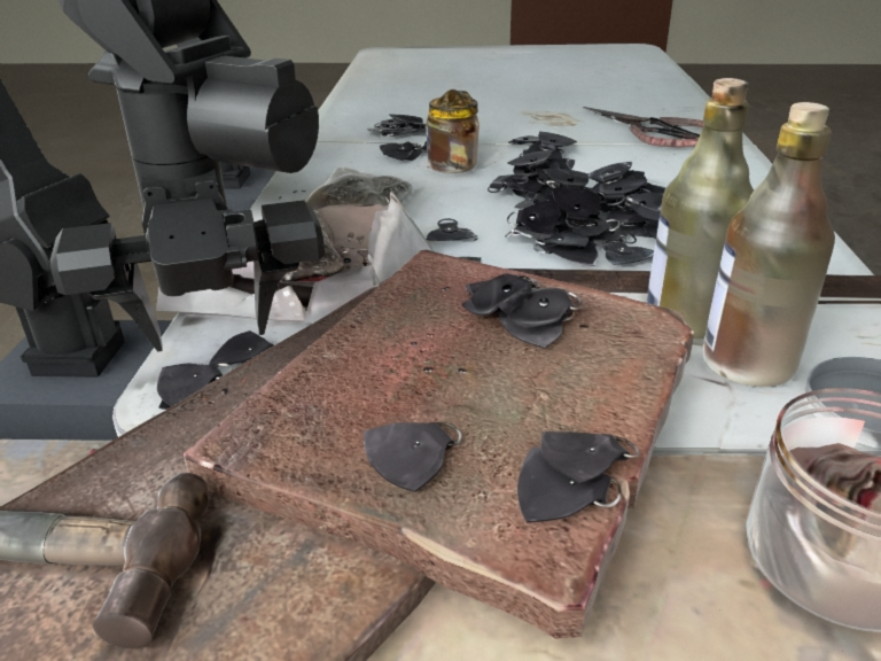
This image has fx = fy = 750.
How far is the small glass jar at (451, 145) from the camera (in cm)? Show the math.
Physical span ≈ 7.7 cm
Opposite edges: (451, 173), (452, 118)
Apparent span = √((452 - 451)² + (173 - 118)²) = 55 px
Depth = focal length · physical span / apparent span = 750 · 7.7 / 55 = 105.0 cm
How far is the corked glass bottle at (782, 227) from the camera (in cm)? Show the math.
Physical span ≈ 20.8 cm
Opposite edges: (744, 384), (807, 130)
Apparent span = √((807 - 744)² + (384 - 130)²) = 262 px
Depth = focal length · physical span / apparent span = 750 · 20.8 / 262 = 59.5 cm
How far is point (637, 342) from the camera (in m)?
0.588
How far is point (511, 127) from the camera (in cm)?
127.9
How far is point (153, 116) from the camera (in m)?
0.479
